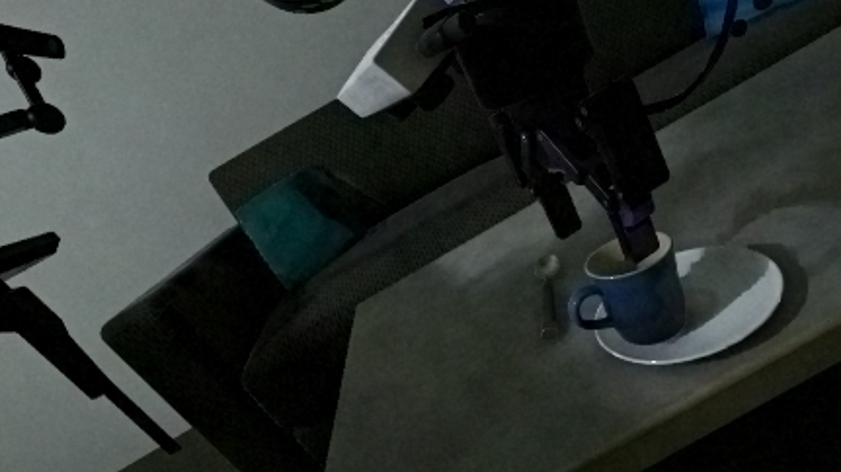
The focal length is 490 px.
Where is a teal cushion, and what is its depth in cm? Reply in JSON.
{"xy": [291, 231], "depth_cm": 114.5}
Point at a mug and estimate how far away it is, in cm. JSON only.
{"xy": [662, 314], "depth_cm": 34.3}
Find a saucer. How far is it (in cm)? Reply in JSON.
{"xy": [730, 311], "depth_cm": 35.5}
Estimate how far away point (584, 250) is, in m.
0.572
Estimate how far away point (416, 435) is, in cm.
43.0
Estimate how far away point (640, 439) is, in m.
0.315
